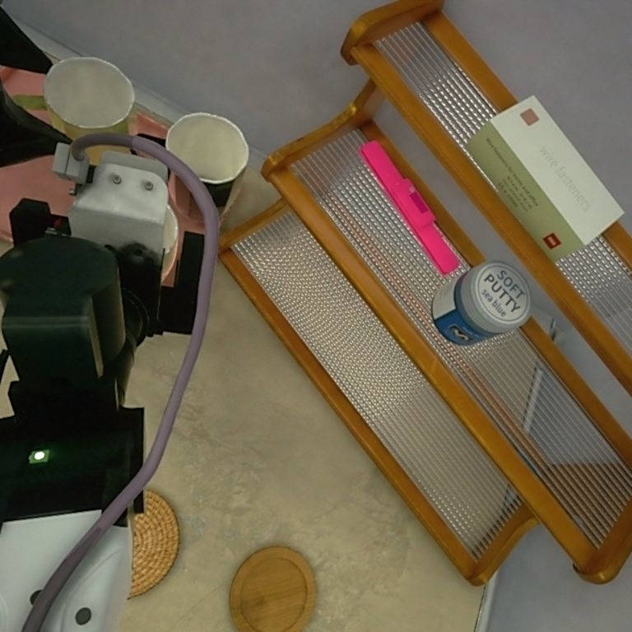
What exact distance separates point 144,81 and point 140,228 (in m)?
0.423

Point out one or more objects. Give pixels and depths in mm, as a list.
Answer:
- plain tan coaster (277,601): 487 mm

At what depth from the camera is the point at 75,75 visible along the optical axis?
0.488m

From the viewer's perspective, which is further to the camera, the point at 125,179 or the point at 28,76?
the point at 28,76

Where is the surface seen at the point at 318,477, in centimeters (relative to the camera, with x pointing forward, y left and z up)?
(54.1, -0.2, -18.5)

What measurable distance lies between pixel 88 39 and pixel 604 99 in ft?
1.965

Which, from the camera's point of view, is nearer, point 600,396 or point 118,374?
point 118,374

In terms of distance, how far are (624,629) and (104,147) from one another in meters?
0.704

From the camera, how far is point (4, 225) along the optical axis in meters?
0.514

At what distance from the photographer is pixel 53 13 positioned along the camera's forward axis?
58.7 cm

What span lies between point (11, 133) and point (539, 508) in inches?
22.86

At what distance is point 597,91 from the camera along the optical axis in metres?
0.414

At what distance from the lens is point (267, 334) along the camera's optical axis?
57.2 centimetres

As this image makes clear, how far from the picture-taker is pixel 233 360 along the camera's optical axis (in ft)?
1.807

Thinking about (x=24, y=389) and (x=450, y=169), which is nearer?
(x=24, y=389)

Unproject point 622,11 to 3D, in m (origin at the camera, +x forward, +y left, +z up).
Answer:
(0.357, -0.232, 0.230)

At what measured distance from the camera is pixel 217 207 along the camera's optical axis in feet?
1.751

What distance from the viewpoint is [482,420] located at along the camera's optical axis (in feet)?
1.451
